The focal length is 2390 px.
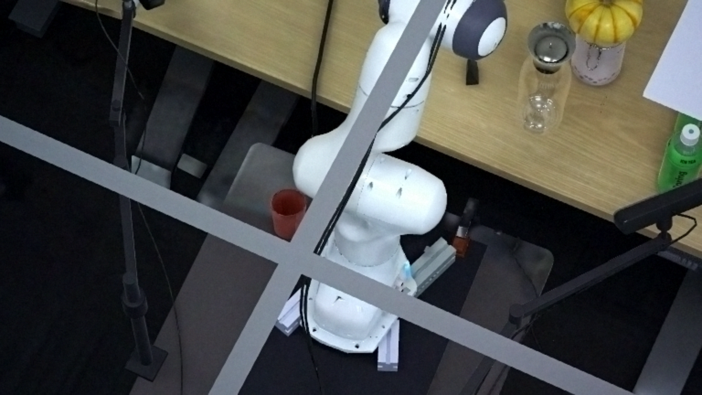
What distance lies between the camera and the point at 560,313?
194.54 inches

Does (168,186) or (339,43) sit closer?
(339,43)

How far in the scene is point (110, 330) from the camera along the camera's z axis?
16.150 ft

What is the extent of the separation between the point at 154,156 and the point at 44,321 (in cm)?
42.4

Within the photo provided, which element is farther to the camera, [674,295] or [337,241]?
[674,295]

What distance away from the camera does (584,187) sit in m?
4.17

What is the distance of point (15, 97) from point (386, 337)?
55.15 inches

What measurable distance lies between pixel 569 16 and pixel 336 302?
630 millimetres

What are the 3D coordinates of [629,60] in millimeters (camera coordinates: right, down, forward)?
(499, -245, 4280)

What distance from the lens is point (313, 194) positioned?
3.83 m

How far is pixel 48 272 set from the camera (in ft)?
16.34

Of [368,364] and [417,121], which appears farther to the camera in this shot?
[368,364]

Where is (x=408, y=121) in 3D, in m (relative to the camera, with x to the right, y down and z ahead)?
(0.089, -0.119, 3.711)

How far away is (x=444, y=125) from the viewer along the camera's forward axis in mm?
4223

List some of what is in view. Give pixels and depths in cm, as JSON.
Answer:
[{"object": "clear carafe", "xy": [539, 86], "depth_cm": 406.7}, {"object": "black cable", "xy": [320, 58], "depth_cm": 425.6}]

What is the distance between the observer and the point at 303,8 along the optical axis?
4325mm

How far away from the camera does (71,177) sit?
5.07 meters

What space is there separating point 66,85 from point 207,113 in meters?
0.32
